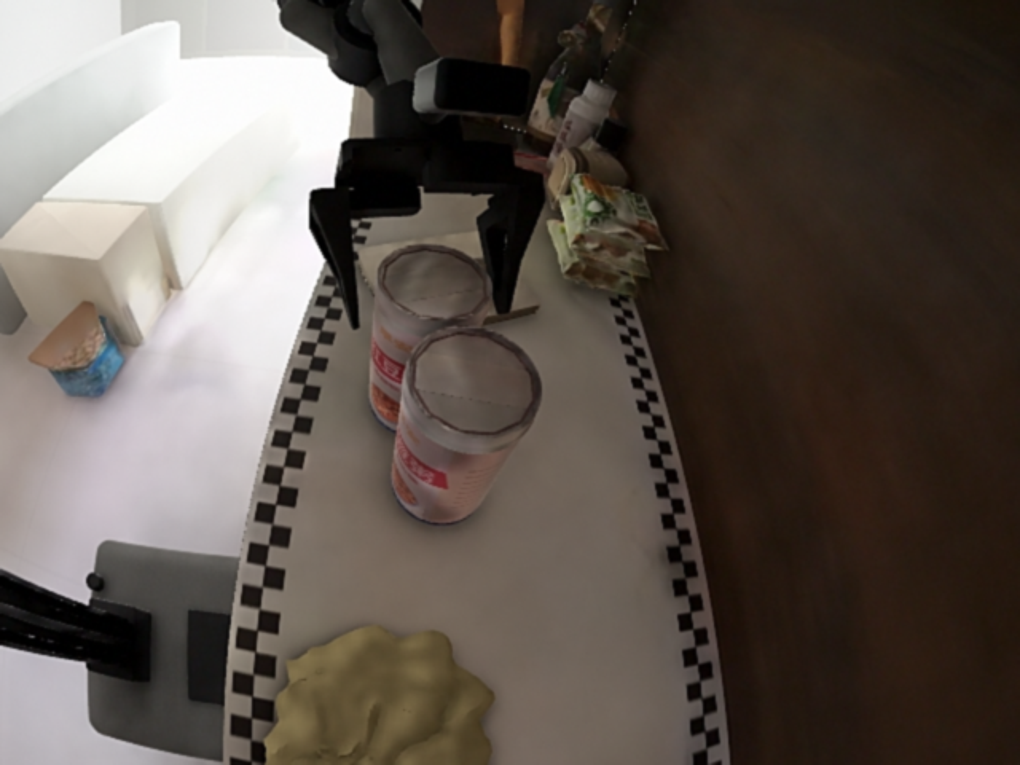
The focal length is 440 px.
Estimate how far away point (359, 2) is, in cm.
18.8
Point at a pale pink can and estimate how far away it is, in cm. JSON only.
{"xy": [418, 467], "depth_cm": 21.8}
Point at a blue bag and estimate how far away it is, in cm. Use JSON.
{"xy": [86, 353], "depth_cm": 86.3}
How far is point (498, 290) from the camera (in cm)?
27.7
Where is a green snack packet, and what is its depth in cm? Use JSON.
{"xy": [606, 200], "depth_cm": 41.1}
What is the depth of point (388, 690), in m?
0.197
